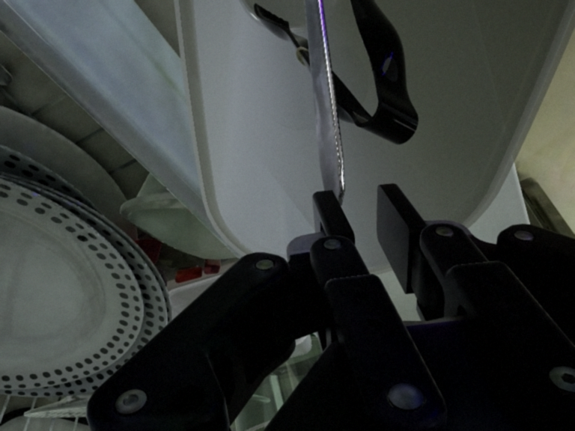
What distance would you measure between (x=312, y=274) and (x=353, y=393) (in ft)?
0.14

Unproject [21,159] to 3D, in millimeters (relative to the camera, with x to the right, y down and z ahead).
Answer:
(-170, -36, 314)

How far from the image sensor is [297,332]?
0.12 m

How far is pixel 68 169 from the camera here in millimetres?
372

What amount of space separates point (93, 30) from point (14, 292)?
0.862 feet

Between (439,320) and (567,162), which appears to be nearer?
(439,320)

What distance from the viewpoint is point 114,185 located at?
39.3cm

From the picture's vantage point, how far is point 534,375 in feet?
0.26

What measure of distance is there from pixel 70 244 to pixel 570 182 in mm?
1717

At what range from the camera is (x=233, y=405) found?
110 millimetres

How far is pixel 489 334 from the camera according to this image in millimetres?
90

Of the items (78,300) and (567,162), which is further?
(567,162)

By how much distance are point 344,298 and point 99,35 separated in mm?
187

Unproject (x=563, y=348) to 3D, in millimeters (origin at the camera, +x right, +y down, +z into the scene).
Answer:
(46, 22, 82)

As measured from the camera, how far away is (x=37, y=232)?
1.146ft

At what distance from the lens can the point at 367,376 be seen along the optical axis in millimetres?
79

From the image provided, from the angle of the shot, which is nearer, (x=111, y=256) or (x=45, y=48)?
(x=45, y=48)
